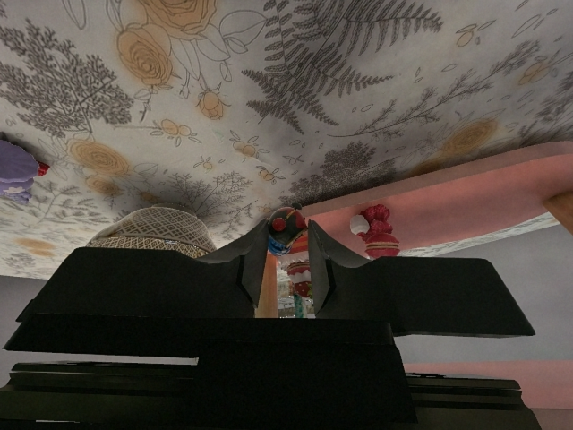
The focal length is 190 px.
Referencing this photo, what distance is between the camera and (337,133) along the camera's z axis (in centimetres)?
16.0

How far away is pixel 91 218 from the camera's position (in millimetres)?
240

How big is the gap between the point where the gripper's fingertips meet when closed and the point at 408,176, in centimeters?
15.6

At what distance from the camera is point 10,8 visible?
92 millimetres

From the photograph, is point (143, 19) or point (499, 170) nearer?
point (143, 19)

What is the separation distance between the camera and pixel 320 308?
0.10 metres

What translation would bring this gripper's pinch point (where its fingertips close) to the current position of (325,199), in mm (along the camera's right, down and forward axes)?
(47, -22, 92)

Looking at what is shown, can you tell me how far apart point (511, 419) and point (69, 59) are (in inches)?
8.36

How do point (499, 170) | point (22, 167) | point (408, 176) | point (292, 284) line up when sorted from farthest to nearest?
1. point (292, 284)
2. point (408, 176)
3. point (499, 170)
4. point (22, 167)

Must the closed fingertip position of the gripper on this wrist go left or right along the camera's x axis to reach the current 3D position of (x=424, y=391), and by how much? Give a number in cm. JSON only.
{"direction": "right", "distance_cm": 2.0}

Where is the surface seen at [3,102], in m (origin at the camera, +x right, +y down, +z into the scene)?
(-0.186, -0.074, 0.125)

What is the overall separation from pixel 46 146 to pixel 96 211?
9.9cm

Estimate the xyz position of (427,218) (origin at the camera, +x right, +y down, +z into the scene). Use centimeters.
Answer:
(17.2, 0.4, 23.2)

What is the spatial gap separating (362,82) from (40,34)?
0.18 m

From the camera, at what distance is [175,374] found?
0.03 meters

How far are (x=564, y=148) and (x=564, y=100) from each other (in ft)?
0.12

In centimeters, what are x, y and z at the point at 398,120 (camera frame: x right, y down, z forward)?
(9.1, -7.6, 15.4)

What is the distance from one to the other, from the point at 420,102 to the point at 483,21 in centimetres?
4.5

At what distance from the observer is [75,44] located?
0.10m

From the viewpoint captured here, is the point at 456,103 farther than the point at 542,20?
Yes

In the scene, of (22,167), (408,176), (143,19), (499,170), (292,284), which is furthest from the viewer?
(292,284)

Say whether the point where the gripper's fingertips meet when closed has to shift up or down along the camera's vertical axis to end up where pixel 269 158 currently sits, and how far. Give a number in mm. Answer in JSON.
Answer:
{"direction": "up", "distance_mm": 55}

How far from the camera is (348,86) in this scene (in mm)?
130

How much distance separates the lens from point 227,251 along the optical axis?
85 millimetres

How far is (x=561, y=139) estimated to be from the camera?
18.1cm

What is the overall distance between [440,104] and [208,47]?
0.545 ft
